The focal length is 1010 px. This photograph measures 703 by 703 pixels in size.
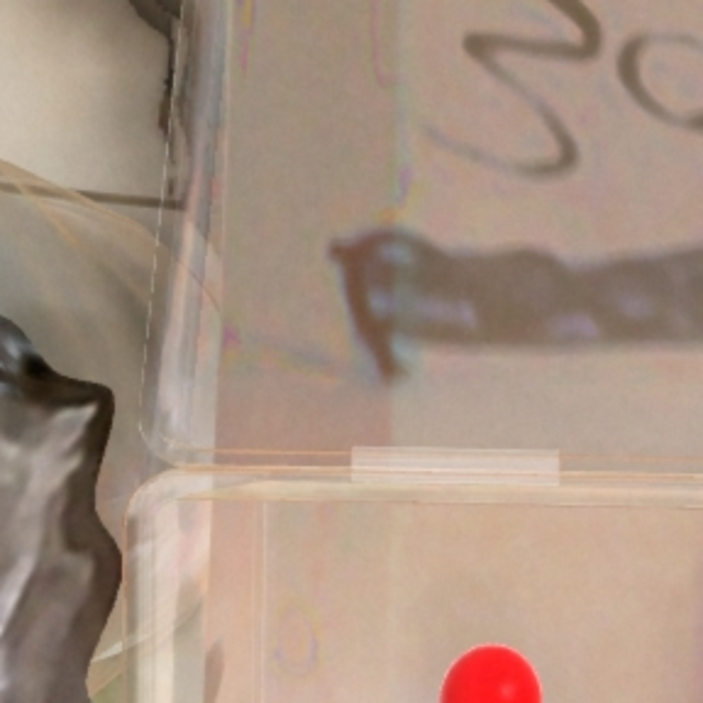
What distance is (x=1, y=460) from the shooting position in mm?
155

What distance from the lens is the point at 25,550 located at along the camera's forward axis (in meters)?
0.16

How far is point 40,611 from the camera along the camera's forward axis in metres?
0.17

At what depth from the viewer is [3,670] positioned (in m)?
0.17

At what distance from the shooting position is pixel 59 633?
0.17m

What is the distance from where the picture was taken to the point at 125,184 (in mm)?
489

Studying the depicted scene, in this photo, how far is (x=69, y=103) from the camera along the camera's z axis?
49.3cm
